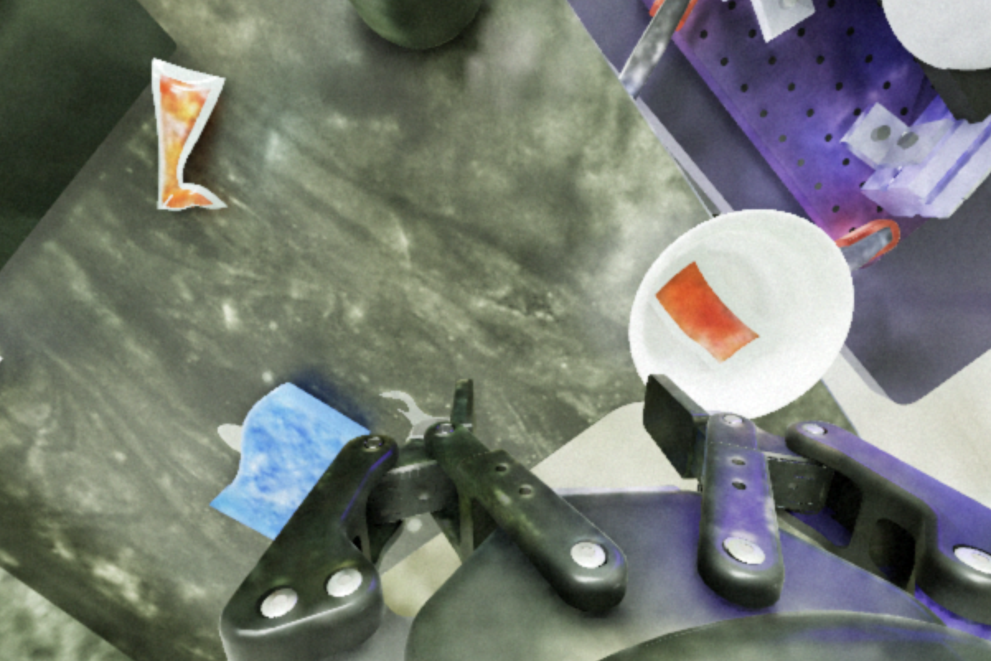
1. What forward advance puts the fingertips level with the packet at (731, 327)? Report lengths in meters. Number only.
0.108
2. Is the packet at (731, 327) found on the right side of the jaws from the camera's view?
yes
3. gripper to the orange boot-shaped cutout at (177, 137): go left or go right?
left
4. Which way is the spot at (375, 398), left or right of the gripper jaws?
left
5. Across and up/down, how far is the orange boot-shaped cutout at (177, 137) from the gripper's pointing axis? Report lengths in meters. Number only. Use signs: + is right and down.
[-0.204, -0.108]
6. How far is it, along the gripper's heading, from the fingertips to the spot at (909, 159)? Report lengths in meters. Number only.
0.183
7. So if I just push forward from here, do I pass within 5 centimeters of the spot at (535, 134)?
no
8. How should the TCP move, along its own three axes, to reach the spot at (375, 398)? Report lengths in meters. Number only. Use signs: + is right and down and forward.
[-0.105, 0.059, 0.128]
